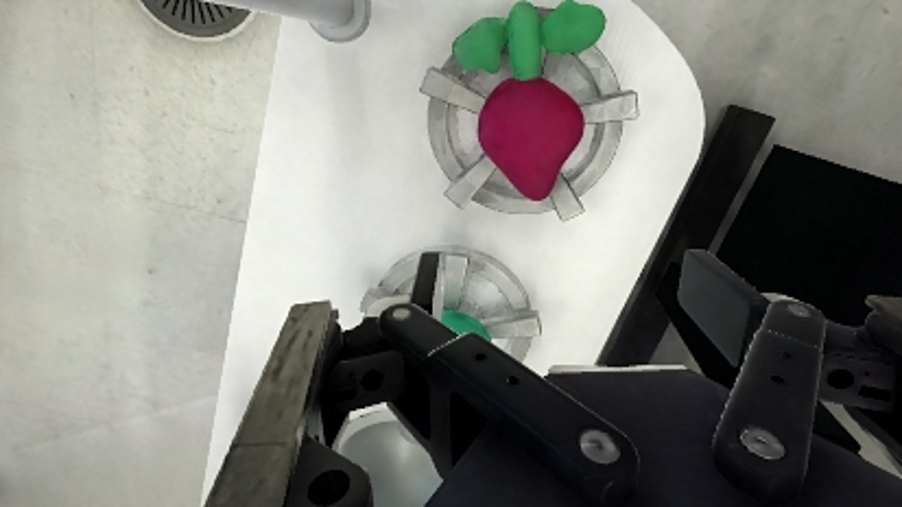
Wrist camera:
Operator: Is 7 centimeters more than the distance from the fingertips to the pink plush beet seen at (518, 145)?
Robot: No
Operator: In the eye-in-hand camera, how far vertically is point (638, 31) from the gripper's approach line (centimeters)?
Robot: up by 8.9
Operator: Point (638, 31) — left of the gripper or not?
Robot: No
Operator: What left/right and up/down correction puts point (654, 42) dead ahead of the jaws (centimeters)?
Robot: right by 8.7, then up by 8.2
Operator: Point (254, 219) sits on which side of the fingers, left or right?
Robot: left
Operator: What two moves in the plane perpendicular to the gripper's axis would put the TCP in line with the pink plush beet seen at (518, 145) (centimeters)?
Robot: left by 0.5, then up by 2.7
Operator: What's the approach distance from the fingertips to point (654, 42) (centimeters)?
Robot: 14.5
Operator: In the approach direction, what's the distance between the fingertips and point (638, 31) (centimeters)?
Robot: 14.6
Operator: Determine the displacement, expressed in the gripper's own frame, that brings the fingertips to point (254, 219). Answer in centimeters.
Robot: left by 20.1, then down by 4.8, then forward by 16.4
